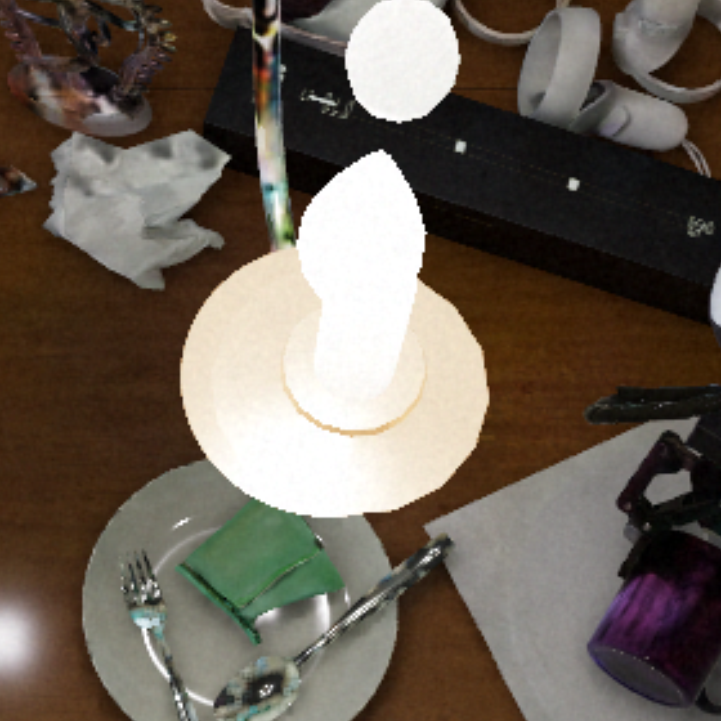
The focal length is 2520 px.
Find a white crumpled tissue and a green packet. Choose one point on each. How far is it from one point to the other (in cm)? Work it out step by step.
White crumpled tissue: pixel (173, 176), depth ≈ 184.1 cm
Green packet: pixel (258, 552), depth ≈ 175.7 cm
Difference across the image ≈ 27.6 cm
Depth difference = 184.1 − 175.7 = 8.4 cm
Total distance = √(difference across the image² + depth difference²) = √(27.6² + 8.4²) = 28.8 cm
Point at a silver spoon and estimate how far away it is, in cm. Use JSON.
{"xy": [238, 699], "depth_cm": 174.2}
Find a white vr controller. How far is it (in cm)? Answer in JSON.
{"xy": [565, 47], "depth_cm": 182.0}
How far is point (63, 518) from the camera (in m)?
1.797
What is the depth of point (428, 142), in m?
1.821
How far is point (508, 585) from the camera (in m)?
1.779
